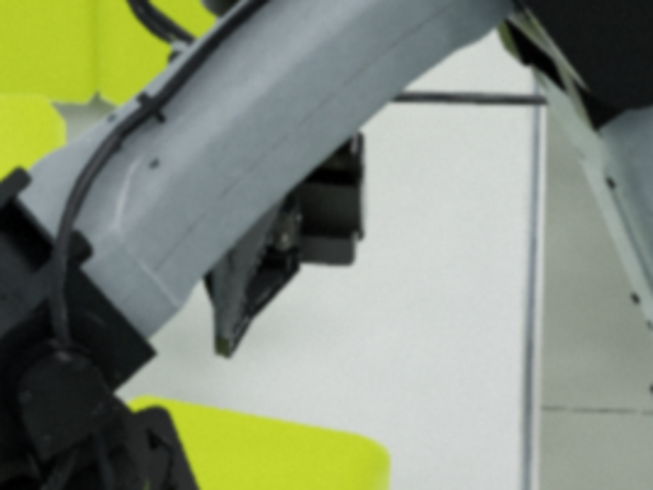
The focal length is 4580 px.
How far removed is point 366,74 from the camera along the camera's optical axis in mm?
1624

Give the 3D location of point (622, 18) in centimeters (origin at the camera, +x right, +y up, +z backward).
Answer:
(10.6, 8.1, -163.9)

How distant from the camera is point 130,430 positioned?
65.51 inches

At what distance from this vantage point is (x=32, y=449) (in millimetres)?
1613

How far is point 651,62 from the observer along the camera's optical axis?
165.6 centimetres

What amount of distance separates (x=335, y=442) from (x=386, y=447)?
0.03m

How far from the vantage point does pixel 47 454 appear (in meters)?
1.61

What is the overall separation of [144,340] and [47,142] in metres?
0.44

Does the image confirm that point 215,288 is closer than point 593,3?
No

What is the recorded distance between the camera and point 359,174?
2.03 metres

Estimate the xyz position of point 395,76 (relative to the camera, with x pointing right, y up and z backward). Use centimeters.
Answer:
(2.5, 6.0, -163.1)

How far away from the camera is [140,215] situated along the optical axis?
160.3 cm

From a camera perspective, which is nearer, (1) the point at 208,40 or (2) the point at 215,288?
(1) the point at 208,40

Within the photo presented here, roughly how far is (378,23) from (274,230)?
0.41 meters

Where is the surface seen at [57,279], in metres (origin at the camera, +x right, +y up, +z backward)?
(-0.093, -0.012, -1.590)

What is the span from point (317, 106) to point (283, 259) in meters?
0.43

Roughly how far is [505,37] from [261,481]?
0.29 metres

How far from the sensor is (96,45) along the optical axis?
2.28 m

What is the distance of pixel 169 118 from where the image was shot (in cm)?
161.5

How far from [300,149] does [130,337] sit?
90 millimetres
